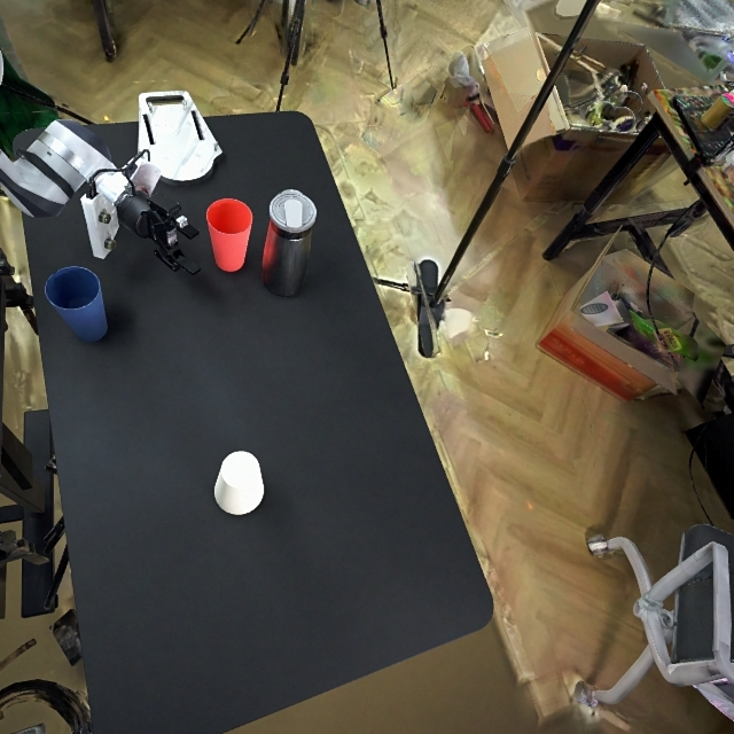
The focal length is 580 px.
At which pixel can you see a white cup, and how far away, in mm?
(241, 468), 940 mm

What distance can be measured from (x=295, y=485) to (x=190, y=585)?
9.66 inches

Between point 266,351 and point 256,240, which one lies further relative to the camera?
point 256,240

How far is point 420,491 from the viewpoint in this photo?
114.3cm

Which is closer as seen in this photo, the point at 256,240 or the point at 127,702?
the point at 127,702

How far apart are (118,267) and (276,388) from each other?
418mm

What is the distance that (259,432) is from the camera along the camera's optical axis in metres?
1.125

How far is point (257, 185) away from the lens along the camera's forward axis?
1374 mm

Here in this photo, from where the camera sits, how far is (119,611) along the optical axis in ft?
3.120

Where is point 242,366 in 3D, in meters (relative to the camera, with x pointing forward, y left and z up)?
(1.175, 0.251, 0.001)

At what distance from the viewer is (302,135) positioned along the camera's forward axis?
4.819 feet

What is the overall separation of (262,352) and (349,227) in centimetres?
39.1

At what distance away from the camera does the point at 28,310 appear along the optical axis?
1196mm

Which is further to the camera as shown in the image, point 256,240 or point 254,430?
point 256,240

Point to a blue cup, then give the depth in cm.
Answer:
[75,294], 108.5 cm

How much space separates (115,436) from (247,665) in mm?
462

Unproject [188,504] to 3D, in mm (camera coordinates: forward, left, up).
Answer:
(1043, 319, -245)

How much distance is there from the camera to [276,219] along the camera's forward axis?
1057 mm

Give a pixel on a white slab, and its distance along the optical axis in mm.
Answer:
(180, 146), 1348 mm

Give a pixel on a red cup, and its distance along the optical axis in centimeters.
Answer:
(234,231), 123.5 centimeters

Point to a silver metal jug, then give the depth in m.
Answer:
[278, 263], 1.154 m

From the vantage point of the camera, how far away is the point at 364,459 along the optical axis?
1146mm
